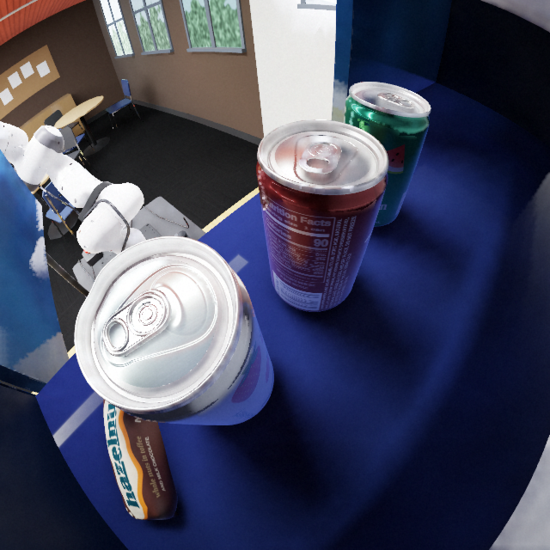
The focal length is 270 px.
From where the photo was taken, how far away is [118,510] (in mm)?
108

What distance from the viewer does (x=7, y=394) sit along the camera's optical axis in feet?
0.375

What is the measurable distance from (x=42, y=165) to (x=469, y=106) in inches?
42.33

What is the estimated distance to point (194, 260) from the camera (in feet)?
0.267

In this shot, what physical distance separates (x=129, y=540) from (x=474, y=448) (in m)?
0.233

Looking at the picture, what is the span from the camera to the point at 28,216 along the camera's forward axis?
0.319 m

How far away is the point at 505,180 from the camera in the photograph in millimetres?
246

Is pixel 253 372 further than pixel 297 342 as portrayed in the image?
No

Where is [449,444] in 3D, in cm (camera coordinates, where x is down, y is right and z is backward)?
(10.6, 10.9, -12.1)

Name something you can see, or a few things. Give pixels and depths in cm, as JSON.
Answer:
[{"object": "red can", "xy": [314, 231], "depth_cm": 10.5}, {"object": "silver soda can", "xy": [195, 314], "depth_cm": 7.0}, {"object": "candy bar", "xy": [135, 460], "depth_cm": 11.2}]

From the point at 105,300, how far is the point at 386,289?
0.171 m

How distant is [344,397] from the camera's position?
0.147 meters

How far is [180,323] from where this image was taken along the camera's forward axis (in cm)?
6.8

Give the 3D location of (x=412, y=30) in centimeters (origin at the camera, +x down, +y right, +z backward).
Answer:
(-35.7, 20.0, -24.5)

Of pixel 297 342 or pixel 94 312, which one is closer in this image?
pixel 94 312

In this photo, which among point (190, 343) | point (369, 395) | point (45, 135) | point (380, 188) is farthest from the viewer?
point (45, 135)

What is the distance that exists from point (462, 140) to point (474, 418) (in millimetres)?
358

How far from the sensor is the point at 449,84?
412 millimetres
